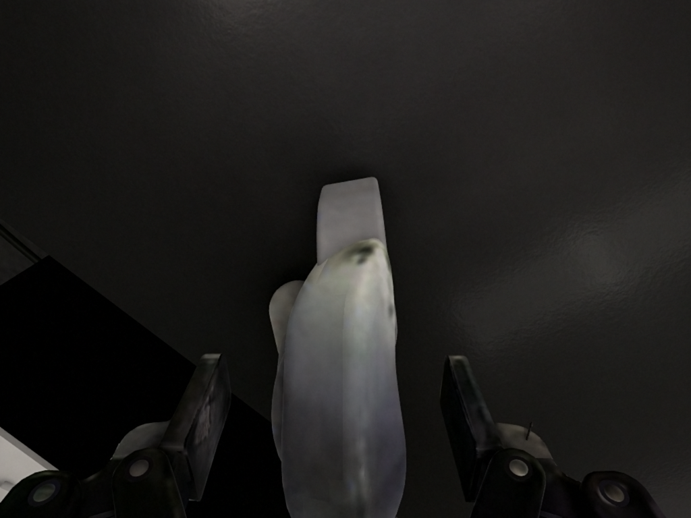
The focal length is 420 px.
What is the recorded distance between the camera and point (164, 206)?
0.725ft

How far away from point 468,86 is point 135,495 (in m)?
0.189

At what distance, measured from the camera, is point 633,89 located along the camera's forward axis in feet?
0.601

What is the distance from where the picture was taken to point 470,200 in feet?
0.689

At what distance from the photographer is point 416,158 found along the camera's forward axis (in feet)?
0.663

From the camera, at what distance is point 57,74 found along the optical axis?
19.4 centimetres

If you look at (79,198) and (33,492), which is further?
(79,198)

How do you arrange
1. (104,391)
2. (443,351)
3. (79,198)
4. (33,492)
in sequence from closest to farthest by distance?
(33,492) < (79,198) < (443,351) < (104,391)

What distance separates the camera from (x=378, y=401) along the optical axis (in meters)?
0.123

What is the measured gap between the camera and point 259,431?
2.379ft

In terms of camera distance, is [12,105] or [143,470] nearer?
[143,470]

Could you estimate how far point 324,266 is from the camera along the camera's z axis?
149mm

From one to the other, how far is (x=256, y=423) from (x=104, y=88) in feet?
2.130

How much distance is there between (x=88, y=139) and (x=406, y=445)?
268 mm

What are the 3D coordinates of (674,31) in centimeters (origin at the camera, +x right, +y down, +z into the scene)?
(13.6, -9.4, 17.3)

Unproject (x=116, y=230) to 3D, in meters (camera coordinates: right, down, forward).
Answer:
(-0.126, -0.016, 0.229)

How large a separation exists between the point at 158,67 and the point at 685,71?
0.231 metres
